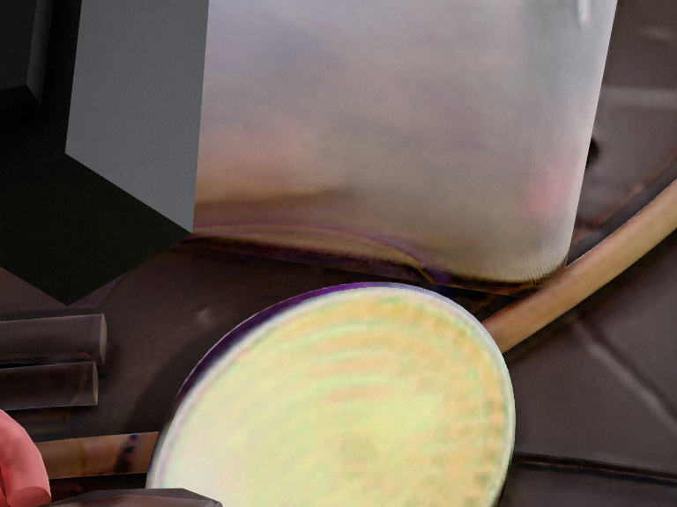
Prompt: Which is more close to camera, the brown curved rod at pixel <596, 272> or the spot at <497, 13>? Answer in JSON.
Response: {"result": "spot at <497, 13>"}

Prompt: which is deeper the dark curved strips at pixel <56, 382> or the spot at <197, 103>
Answer in JSON.
Response: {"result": "dark curved strips at pixel <56, 382>"}

Prompt: What is the Euclidean distance between the dark curved strips at pixel <56, 382> and the spot at <270, 407>, in cm? Answer in JSON.
Response: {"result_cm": 6.9}

Prompt: Range to the spot at <658, 475>, in cm? Answer in JSON.
Response: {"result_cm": 61.3}

Prompt: What is the depth value of the spot at <495, 66>, in cm? Answer in JSON.
Response: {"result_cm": 56.1}

Prompt: How far into the scene is the spot at <472, 364>, counting from the camera, in cm? Answer in JSON.
Response: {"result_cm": 59.9}

